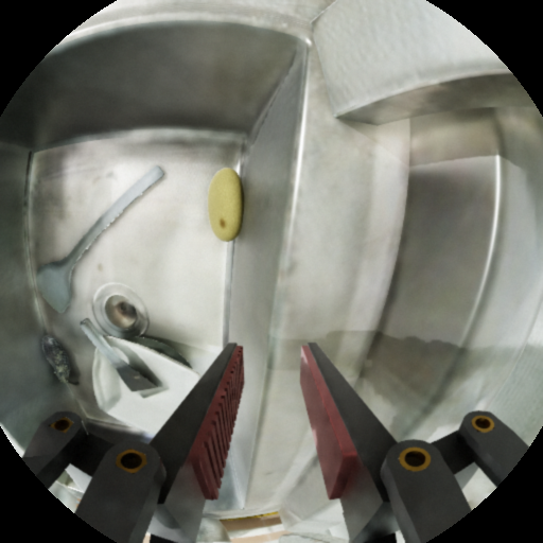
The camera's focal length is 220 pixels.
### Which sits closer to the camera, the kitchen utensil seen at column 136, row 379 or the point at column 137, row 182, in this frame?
the point at column 137, row 182

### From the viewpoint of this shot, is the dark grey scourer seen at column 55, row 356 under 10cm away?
no

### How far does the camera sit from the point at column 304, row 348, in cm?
9.5cm

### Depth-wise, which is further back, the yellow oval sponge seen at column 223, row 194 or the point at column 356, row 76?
the yellow oval sponge seen at column 223, row 194

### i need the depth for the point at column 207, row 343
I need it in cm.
35.7cm

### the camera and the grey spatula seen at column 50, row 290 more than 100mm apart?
yes

